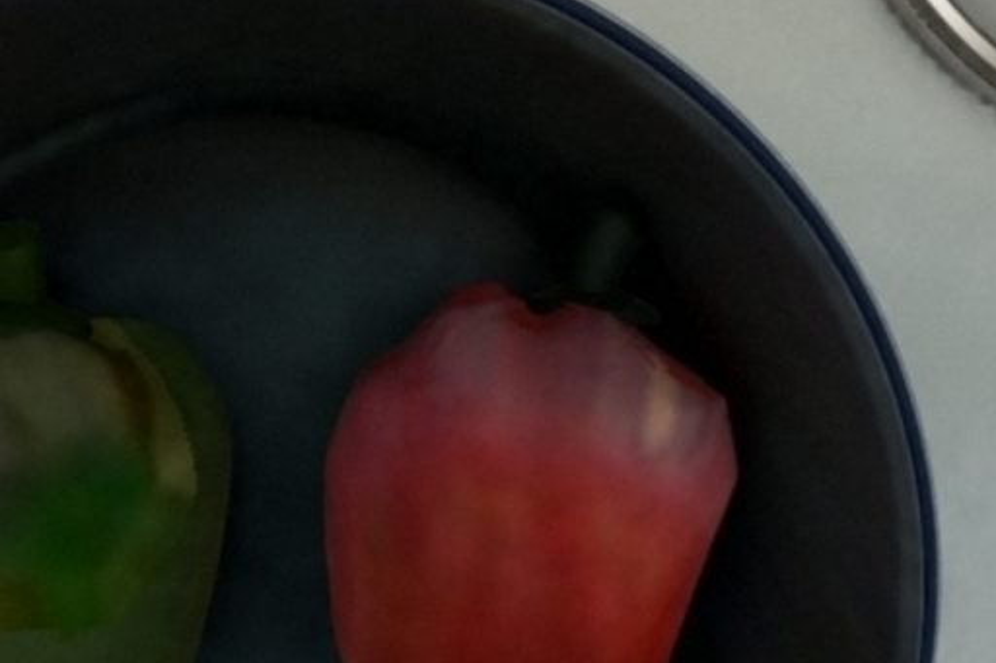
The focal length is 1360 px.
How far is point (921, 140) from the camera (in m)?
0.261
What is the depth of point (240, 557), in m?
0.239
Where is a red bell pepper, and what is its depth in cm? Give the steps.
Position in the image: (535, 539)
Edge pixels: (332, 436), (701, 570)
Size in pixels = sqrt((701 - 332)^2 + (570 - 436)^2) = 393 px
Physical size ≈ 5.8 cm
Distance = focal length * physical size / size in pixels = 1360 * 5.8 / 393 = 20.1 cm
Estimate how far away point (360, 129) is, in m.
0.228
